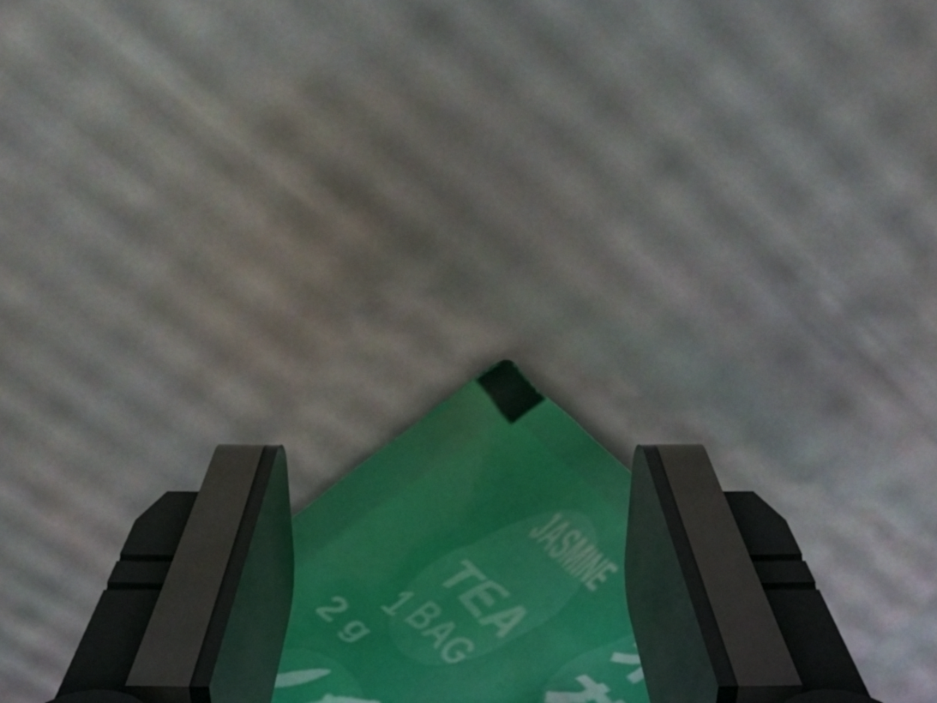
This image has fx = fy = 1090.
In the end effector's own frame, reaching pixel 502,609 takes a move of one centimetre to the right, four centimetres down and four centimetres forward.
In the end effector's own frame, reaching pixel 315,542 takes a move of two centimetres to the left, three centimetres down and four centimetres forward.
In the end effector's own frame, reaching pixel 512,662 takes a move of one centimetre to the right, six centimetres down and four centimetres forward.
